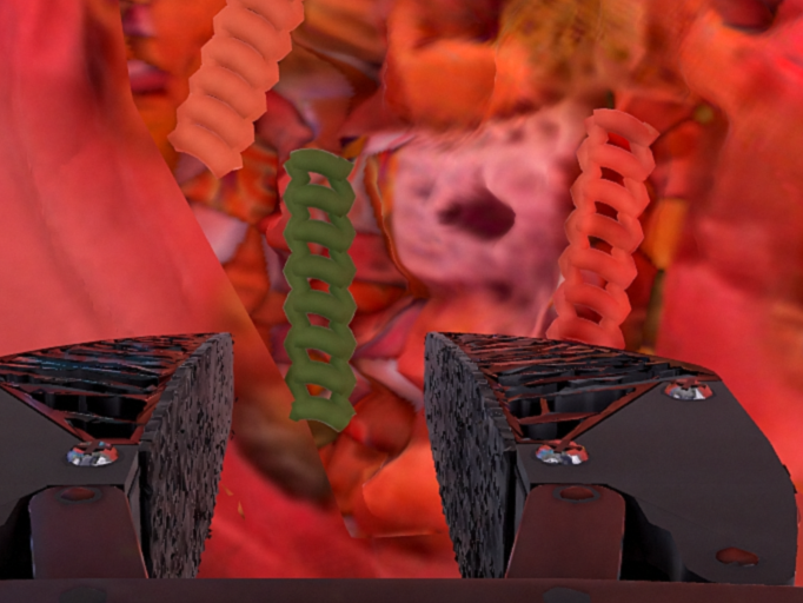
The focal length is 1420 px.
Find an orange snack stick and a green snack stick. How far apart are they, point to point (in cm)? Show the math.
Orange snack stick: at (226, 84), depth ≈ 25.7 cm
Green snack stick: at (312, 230), depth ≈ 25.6 cm
Gap across the image ≈ 3.1 cm
Depth gap = 25.7 - 25.6 = 0.1 cm
Straight-line distance = √(gap across the image² + depth gap²) = √(3.1² + 0.1²) = 3.1 cm
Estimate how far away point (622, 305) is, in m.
0.257
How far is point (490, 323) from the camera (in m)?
0.265
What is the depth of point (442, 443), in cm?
17.9
